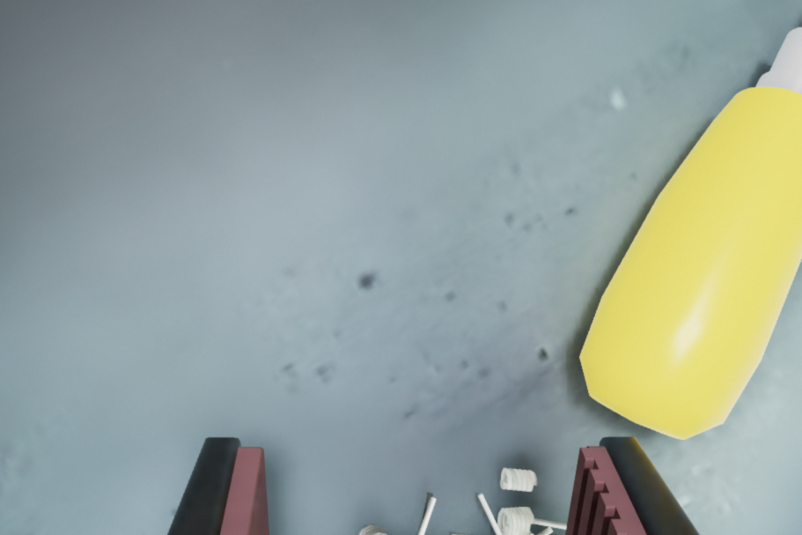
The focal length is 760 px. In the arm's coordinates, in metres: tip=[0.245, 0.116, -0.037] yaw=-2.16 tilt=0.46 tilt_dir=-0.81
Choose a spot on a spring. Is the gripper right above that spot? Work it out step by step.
Spring: pixel (512, 517)
Where the gripper would land: (376, 443)
Gap right in the image ~ 0.023 m
Gap up in the image ~ -0.012 m
Image right, in the arm's axes = (cos(yaw), sin(yaw)) = (cos(-2.16), sin(-2.16)) = (-0.556, -0.831)
Image up, in the arm's axes = (-sin(yaw), cos(yaw)) = (0.831, -0.556)
Move = gap right * image right + gap up * image up = 0.023 * (-0.556, -0.831) + (-0.012) * (0.831, -0.556) = (-0.023, -0.012) m
New position = tip + move = (0.245, 0.116) + (-0.023, -0.012) = (0.222, 0.104) m
Length of the move = sqrt((-0.023)**2 + (-0.012)**2) = 0.026 m
Lined up (within 0.02 m)? 0.026 >= 0.02, so no
